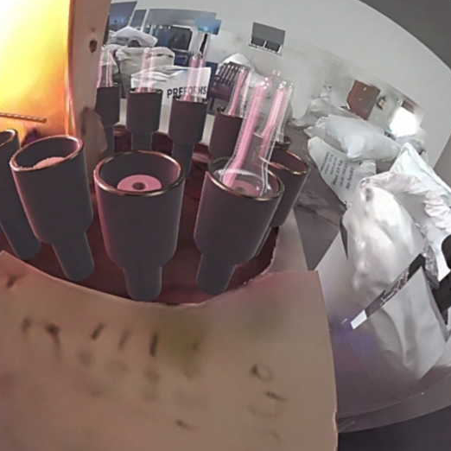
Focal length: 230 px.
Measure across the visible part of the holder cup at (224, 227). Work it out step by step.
Actual size ≈ 3.6 cm
Opposite edges: (197, 219), (262, 238)
Size in the image = √((262 − 197)² + (238 − 219)²) = 68 px
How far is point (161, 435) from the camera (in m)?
0.064
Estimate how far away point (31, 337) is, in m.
0.072
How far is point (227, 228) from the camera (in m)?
0.107
